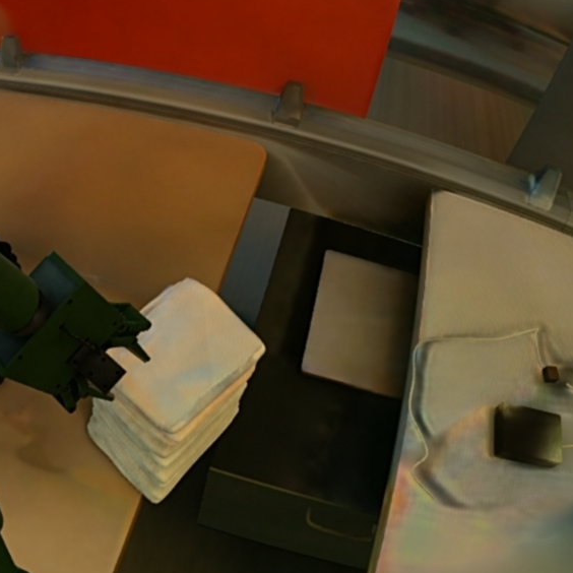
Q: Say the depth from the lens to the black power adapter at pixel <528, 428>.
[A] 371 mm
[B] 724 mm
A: [B]
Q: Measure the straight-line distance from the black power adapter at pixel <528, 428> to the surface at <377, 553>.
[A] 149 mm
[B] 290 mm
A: [B]
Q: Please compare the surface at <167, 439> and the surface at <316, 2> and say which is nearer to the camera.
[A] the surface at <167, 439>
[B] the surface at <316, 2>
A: [A]
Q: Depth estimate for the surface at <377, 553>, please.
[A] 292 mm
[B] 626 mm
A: [B]
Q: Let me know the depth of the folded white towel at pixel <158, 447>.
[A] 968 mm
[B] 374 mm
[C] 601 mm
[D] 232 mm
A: [C]
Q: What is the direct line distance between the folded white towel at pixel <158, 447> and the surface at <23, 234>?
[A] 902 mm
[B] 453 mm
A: [B]
